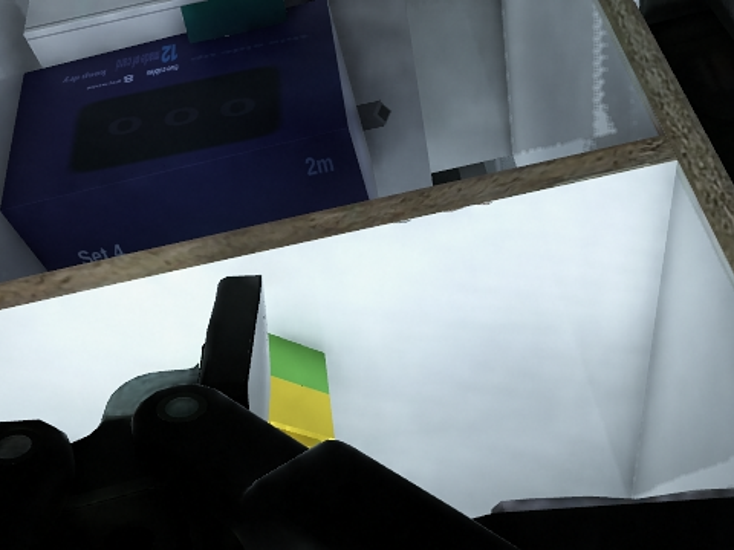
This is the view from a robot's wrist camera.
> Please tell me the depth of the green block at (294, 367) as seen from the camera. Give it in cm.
33.2 centimetres
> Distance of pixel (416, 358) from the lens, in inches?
14.2 inches
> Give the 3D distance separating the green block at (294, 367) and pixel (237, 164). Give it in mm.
137 millimetres
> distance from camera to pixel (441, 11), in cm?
58.8 centimetres
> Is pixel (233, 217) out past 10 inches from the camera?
yes
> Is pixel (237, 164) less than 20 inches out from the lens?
yes
